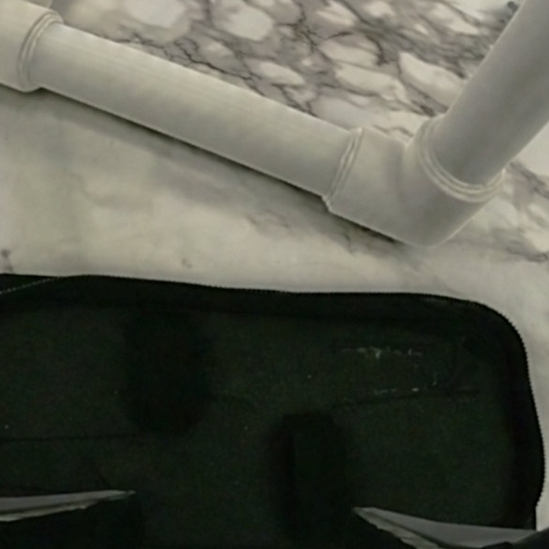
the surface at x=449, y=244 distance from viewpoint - 21.8 centimetres
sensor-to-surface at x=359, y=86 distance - 23.6 centimetres
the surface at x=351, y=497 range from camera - 17.7 centimetres
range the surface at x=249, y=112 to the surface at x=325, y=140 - 2.7 centimetres
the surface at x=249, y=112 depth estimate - 18.5 centimetres
